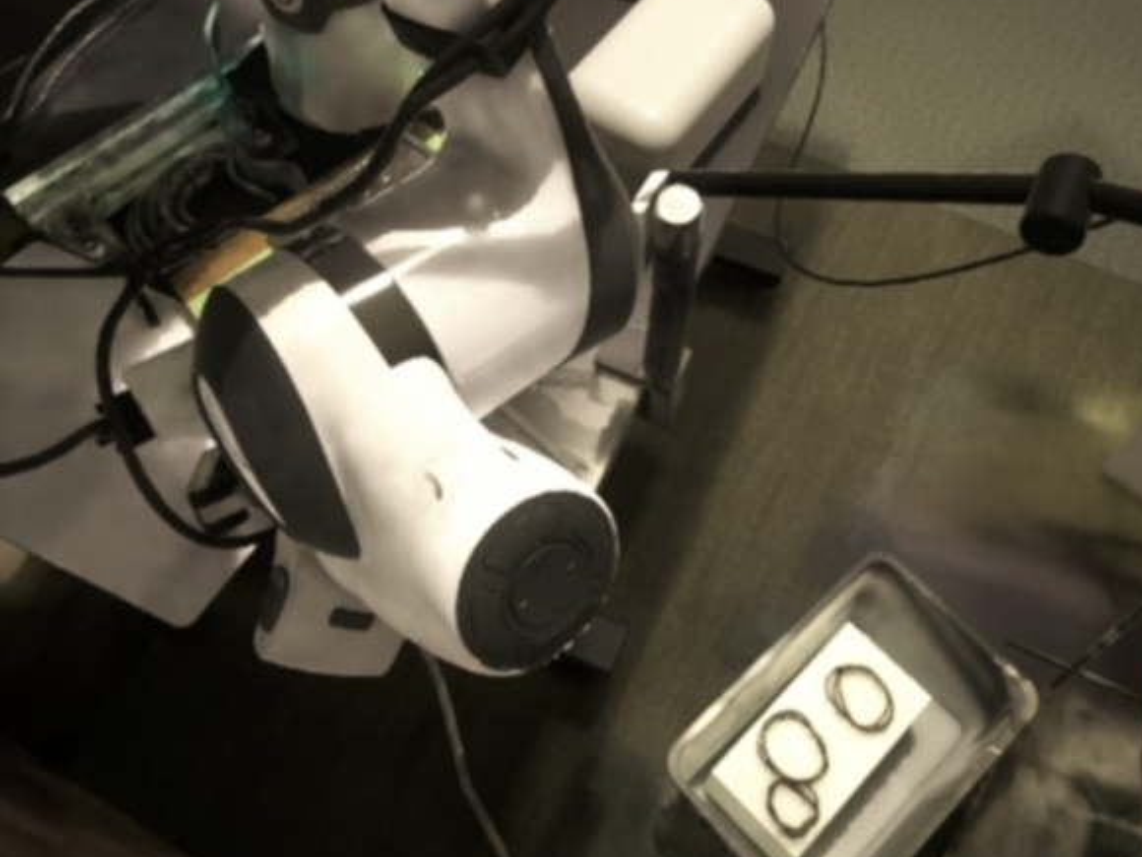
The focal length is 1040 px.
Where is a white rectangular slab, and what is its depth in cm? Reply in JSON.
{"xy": [822, 773], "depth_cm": 129.0}
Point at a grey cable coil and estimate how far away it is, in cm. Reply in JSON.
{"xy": [260, 172], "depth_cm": 83.0}
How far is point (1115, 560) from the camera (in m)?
1.591
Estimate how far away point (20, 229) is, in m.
0.820
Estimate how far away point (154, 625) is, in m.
1.522
